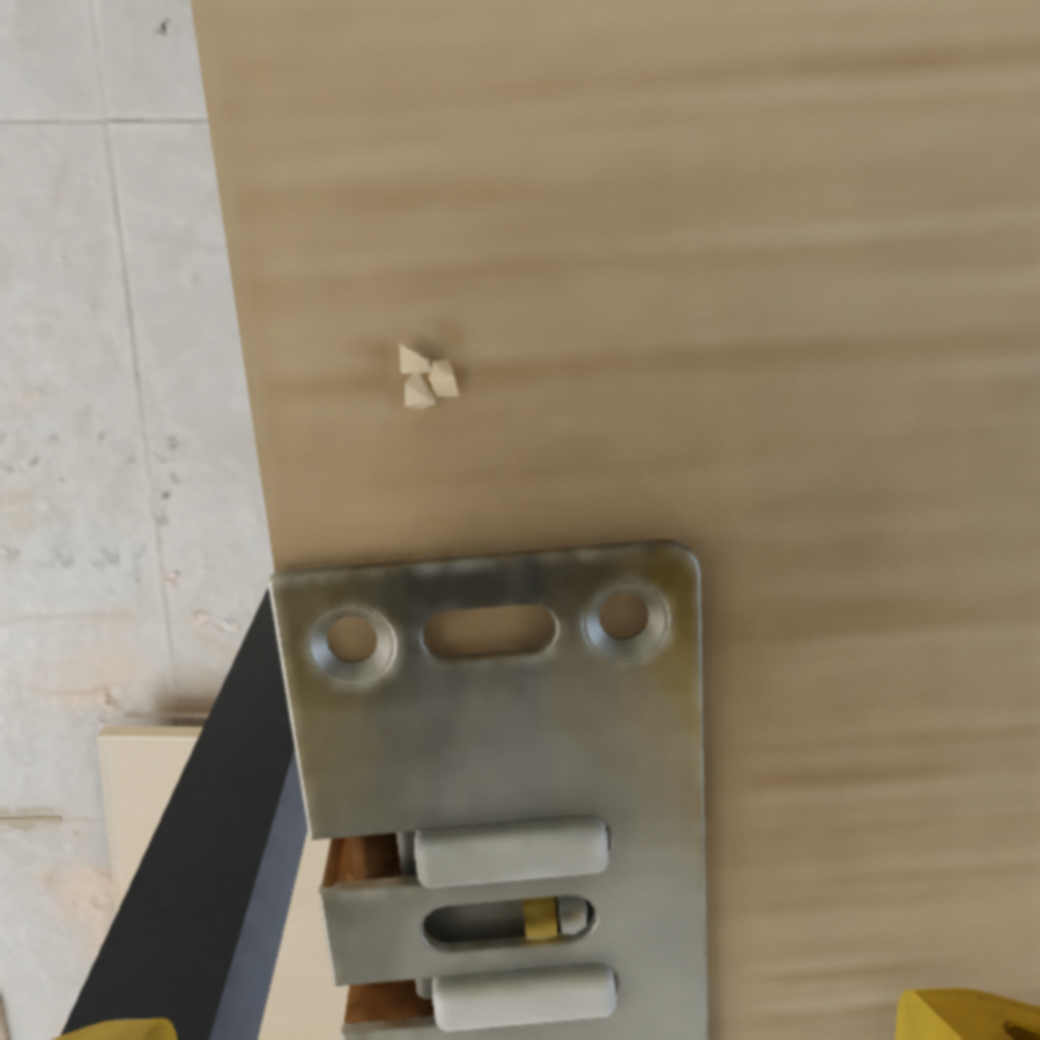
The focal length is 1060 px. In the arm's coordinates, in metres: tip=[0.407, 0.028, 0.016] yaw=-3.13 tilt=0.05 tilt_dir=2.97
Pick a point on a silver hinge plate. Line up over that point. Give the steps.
Silver hinge plate: pixel (517, 849)
Going straight down, the gripper lands at: (527, 937)
Error right in the picture: about -0.001 m
Error up in the picture: about 0.012 m
Picture right, in the arm's axes = (cos(yaw), sin(yaw)) = (cos(-3.13), sin(-3.13)) = (-1.000, -0.012)
Picture up, in the arm's axes = (-sin(yaw), cos(yaw)) = (0.012, -1.000)
Move = error right * picture right + error up * picture up = -0.001 * (-1.000, -0.012) + 0.012 * (0.012, -1.000) = (0.001, -0.012) m
Target = tip + move = (0.407, 0.028) + (0.001, -0.012) = (0.408, 0.016) m
Length of the move = sqrt(0.001^2 + (-0.012)^2) = 0.012 m
Already lined up (within 0.02 m)? 0.012 < 0.02, so yes
